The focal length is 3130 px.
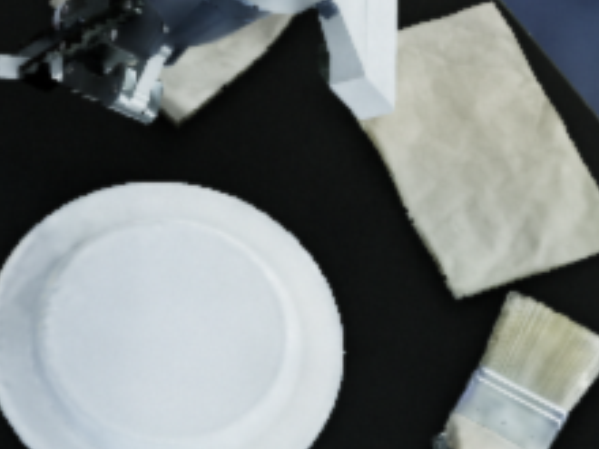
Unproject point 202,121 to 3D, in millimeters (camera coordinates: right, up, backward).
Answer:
(-53, 57, -1729)

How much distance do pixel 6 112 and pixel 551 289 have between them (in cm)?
31.3

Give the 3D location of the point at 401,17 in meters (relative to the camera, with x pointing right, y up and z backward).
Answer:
(0.058, 0.117, -1.776)

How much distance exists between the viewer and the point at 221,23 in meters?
1.557

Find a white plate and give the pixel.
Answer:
[164,300]

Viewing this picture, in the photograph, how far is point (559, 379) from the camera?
1.664 metres

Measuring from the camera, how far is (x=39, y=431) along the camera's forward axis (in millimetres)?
1626

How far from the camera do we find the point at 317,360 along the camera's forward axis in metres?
1.665

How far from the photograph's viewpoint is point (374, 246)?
1706 mm

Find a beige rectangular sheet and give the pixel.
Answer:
(480,118)

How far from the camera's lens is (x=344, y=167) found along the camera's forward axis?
67.97 inches

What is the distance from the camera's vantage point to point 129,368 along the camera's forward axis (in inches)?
64.50

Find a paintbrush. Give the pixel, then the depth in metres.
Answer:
(529,374), 1.664 metres

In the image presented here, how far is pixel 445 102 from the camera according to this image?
1748mm
